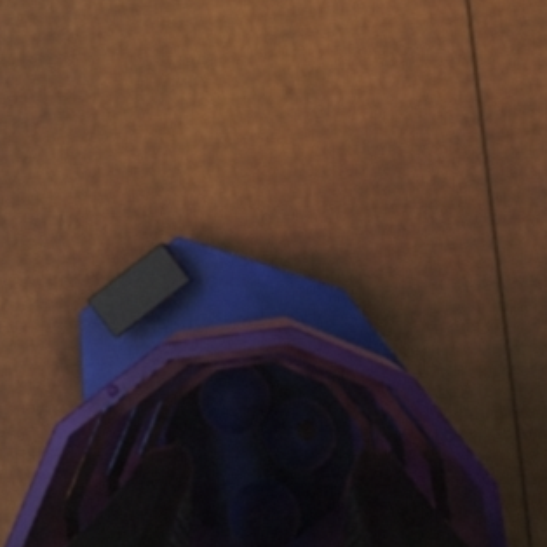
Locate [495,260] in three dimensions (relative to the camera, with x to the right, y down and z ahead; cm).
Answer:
(5.3, -0.3, 20.5)

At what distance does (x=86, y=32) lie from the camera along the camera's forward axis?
205 millimetres

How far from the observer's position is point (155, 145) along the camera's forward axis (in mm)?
205

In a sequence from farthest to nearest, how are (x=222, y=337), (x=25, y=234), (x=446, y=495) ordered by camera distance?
1. (x=25, y=234)
2. (x=446, y=495)
3. (x=222, y=337)

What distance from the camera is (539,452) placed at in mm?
202

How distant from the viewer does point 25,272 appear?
0.204 m

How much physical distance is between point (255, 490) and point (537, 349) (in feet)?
0.242

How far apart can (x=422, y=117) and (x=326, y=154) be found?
0.025m

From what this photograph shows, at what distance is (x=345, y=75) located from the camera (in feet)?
0.675

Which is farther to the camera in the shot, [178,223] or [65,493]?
[178,223]

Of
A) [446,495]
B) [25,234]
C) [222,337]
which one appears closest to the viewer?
[222,337]

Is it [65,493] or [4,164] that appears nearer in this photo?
[65,493]

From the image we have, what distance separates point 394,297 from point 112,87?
85 millimetres

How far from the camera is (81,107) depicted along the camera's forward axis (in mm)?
205

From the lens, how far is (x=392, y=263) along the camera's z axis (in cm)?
20.5

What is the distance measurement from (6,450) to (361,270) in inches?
3.72

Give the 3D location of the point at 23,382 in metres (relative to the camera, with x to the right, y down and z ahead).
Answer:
(-0.060, 0.026, 0.203)

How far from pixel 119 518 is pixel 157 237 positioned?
0.112 metres

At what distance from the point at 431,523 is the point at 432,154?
121 mm

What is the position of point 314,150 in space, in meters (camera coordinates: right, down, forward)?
(0.010, -0.030, 0.205)

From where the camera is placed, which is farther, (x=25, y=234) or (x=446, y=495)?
(x=25, y=234)

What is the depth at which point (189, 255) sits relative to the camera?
190 mm

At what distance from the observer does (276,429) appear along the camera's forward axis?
17.8 cm
